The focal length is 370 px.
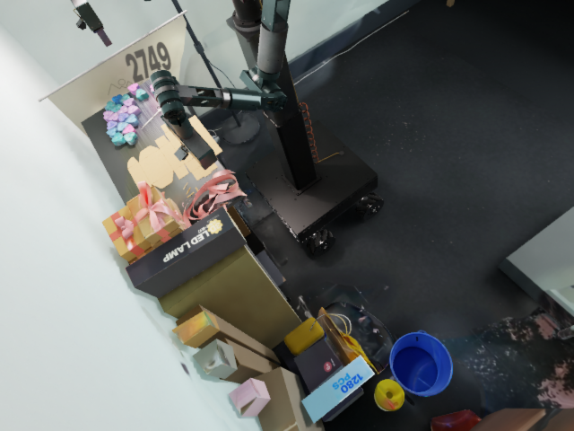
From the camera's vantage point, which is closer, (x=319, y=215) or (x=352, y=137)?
(x=319, y=215)

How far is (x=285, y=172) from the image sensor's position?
2.05 meters

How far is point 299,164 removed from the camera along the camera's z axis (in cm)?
189.4

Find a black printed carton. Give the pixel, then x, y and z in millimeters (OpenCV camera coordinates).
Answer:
(217, 243), at (-188, 77, 1010)

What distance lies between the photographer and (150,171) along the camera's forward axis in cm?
122.7

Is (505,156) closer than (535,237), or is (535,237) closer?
(535,237)

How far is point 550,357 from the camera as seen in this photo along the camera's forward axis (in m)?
1.72

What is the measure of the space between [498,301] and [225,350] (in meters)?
1.46

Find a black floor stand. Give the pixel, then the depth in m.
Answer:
(243, 134), 2.683 m

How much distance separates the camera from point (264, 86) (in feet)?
3.35

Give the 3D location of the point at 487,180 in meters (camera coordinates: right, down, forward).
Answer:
(1.171, -0.202, 2.176)

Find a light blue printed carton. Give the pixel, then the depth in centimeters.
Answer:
[351,372], 135.5 centimeters

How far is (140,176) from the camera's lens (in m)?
1.23

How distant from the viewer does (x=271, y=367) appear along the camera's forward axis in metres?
1.63

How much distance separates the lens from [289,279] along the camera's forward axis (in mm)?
2135

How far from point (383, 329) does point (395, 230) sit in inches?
23.09

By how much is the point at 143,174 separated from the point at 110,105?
375 millimetres

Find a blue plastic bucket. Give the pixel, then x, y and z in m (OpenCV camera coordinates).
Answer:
(430, 376), at (0.683, 0.764, 1.769)

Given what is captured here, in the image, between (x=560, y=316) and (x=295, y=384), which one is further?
(x=560, y=316)

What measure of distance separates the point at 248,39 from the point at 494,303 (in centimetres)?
167.4

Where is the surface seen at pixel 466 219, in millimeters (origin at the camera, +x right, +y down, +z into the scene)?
(1011, 23, 2094)

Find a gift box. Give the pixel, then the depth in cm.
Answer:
(153,211), 95.5 cm
